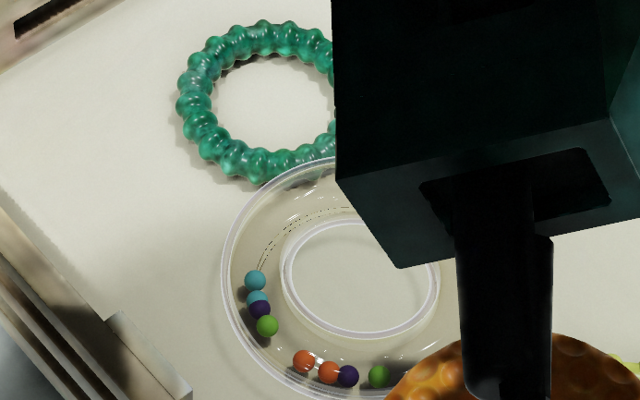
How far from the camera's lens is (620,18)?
19.1 cm

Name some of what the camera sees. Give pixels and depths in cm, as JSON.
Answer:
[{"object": "green ring", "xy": [259, 173], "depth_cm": 49.1}]

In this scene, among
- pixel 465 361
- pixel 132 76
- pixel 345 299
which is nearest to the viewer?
pixel 465 361

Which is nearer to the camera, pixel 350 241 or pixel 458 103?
pixel 458 103

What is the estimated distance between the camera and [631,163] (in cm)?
19.0

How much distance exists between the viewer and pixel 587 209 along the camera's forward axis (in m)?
0.20

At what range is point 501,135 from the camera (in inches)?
7.37

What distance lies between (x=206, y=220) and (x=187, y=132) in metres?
0.03

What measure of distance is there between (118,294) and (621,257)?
0.16 metres

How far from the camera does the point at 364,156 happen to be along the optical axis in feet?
0.64

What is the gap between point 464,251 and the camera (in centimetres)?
18.9

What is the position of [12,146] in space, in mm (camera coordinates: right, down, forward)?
(-100, -17, 501)

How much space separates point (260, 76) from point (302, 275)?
79 mm

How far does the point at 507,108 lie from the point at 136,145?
0.33m

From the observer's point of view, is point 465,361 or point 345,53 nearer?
point 465,361

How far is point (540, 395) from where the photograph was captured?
179mm

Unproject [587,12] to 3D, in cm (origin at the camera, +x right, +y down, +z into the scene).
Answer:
(3.3, -2.3, 19.2)

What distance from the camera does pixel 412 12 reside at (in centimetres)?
20.3
